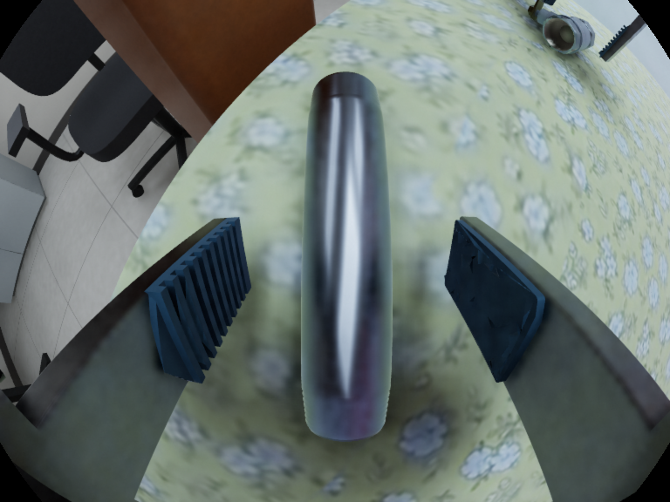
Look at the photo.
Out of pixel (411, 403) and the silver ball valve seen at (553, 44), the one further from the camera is the silver ball valve seen at (553, 44).
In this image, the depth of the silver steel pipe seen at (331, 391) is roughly 7.4 cm.
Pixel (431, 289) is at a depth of 10.9 cm.
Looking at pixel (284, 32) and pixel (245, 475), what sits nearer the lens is pixel (245, 475).
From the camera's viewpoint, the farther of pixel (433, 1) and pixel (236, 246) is pixel (433, 1).
